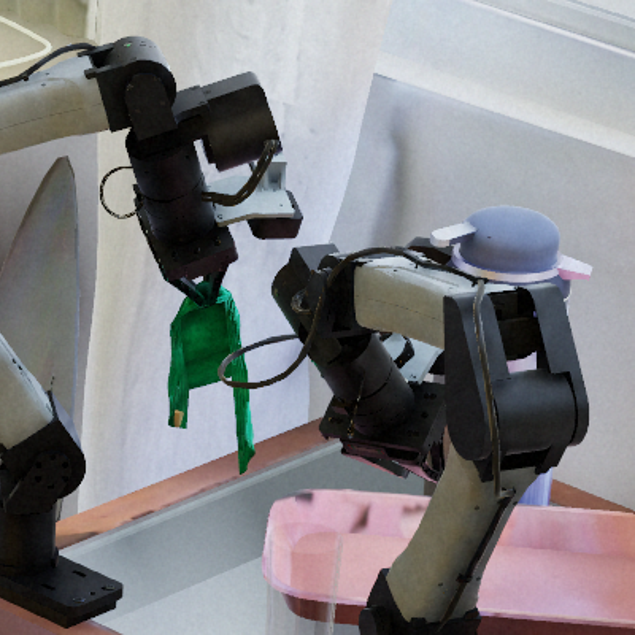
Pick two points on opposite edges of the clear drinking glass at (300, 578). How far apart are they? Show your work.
Actual size: about 5.9 cm
Endpoints: (267, 578), (338, 579)
Size in pixels = sqrt((338 - 267)^2 + (579 - 578)^2) = 71 px
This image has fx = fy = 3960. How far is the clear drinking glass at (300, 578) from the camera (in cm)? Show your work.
Distance = focal length * actual size / size in pixels = 3960 * 5.9 / 71 = 329.1 cm
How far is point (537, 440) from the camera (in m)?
2.991
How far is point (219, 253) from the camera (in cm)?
340.7
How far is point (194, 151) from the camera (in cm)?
337.4
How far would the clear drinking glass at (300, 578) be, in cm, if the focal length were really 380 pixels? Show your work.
Distance = focal length * actual size / size in pixels = 380 * 5.9 / 71 = 31.6 cm
